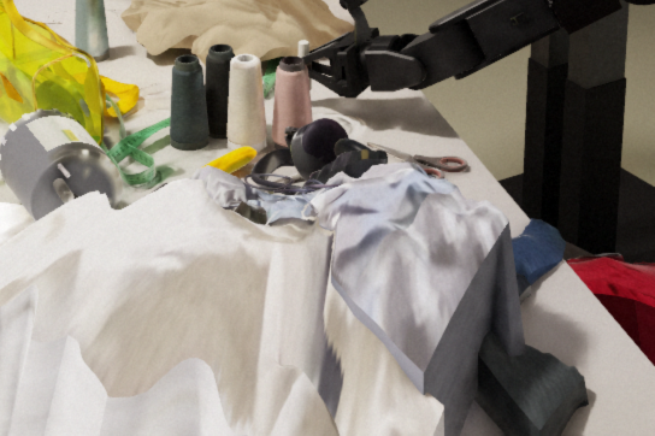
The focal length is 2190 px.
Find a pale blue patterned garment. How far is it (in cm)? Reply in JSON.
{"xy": [401, 272], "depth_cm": 223.5}
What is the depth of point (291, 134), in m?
2.76
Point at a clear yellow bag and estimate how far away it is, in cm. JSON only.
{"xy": [7, 46], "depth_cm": 279.1}
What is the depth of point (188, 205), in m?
2.35
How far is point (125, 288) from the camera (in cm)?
218.4
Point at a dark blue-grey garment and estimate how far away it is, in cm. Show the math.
Pixel: (531, 379)
Edges: (478, 375), (574, 411)
Size in the image = √((574 − 478)² + (411 − 375)²) = 103 px
Actual size ≈ 10.6 cm
Depth = focal length × actual size / size in the image = 2190 × 10.6 / 103 = 225.4 cm
